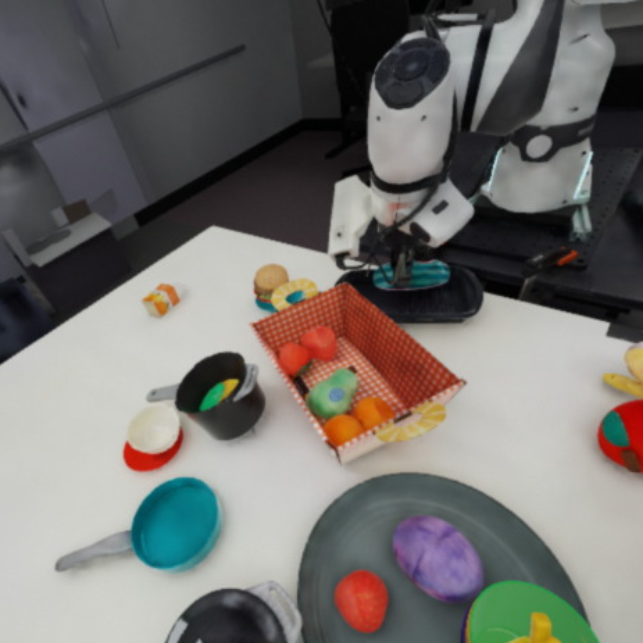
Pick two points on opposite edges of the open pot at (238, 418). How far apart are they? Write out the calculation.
Actual size ≈ 11.9 cm
Edge pixels: (194, 423), (234, 353)
Size in pixels = √((234 - 194)² + (423 - 353)²) = 81 px
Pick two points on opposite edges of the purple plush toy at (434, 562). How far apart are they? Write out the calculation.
Actual size ≈ 6.5 cm
Edge pixels: (413, 583), (462, 535)
Size in pixels = √((462 - 413)² + (583 - 535)²) = 69 px
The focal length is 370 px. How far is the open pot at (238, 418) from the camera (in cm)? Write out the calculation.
Distance from the camera = focal length · actual size / size in pixels = 370 · 11.9 / 81 = 54.4 cm
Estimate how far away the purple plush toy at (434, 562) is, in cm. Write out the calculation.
Distance from the camera = focal length · actual size / size in pixels = 370 · 6.5 / 69 = 34.9 cm
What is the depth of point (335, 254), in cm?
52.0
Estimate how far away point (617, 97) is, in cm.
96.3
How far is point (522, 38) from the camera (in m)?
0.36
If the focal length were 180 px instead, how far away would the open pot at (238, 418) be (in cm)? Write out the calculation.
Distance from the camera = focal length · actual size / size in pixels = 180 · 11.9 / 81 = 26.4 cm
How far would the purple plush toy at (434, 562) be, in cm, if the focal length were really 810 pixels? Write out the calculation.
Distance from the camera = focal length · actual size / size in pixels = 810 · 6.5 / 69 = 76.3 cm
